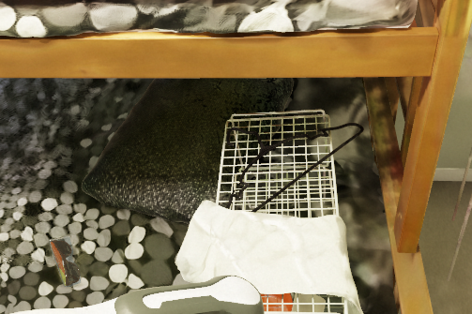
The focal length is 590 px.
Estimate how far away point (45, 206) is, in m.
1.760
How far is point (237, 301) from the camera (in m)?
0.880
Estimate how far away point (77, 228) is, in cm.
170.4
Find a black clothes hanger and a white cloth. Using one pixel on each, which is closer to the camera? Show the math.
Black clothes hanger: pixel (261, 155), depth ≈ 134.2 cm
White cloth: pixel (323, 268), depth ≈ 107.8 cm
Compare the depths: 107.8 < 134.2
Answer: white cloth
